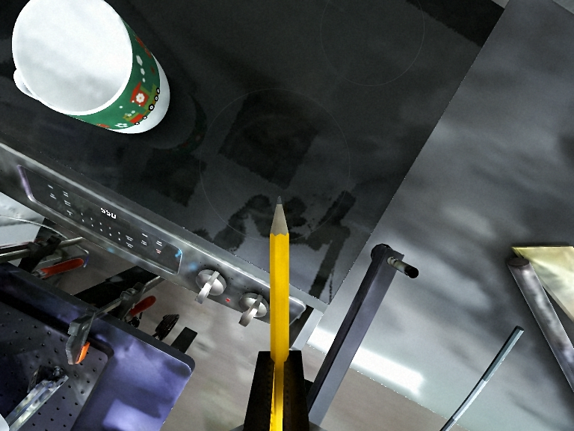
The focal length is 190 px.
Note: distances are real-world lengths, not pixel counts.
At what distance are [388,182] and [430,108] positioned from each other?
12.4cm

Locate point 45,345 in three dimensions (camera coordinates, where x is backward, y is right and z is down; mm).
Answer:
(-336, -436, 235)

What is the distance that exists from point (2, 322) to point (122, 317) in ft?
0.555

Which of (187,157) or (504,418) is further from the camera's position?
(504,418)

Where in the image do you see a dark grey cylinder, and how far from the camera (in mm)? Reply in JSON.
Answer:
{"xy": [566, 357], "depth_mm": 300}

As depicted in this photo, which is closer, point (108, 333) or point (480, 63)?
point (480, 63)

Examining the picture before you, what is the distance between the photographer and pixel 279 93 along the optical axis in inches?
10.91

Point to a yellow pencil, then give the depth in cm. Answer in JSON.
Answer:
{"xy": [282, 352], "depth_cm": 7.1}

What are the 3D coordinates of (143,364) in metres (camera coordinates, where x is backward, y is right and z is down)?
(-0.355, -0.273, 0.285)

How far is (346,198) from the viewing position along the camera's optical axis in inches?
11.46

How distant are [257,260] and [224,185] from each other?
128 mm

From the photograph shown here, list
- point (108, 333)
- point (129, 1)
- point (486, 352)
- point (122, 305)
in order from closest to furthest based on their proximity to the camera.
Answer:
point (129, 1) → point (486, 352) → point (108, 333) → point (122, 305)

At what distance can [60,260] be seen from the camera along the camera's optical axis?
1.117 metres

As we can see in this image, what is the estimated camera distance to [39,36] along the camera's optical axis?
200 millimetres

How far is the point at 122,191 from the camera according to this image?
28.9cm

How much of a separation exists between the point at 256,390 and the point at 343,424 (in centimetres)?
200.3

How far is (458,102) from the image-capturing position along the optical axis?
285 millimetres

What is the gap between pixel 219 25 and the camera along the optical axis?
0.269 meters

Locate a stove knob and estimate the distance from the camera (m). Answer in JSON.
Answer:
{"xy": [211, 280], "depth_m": 0.287}

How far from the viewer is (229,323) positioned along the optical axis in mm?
1287
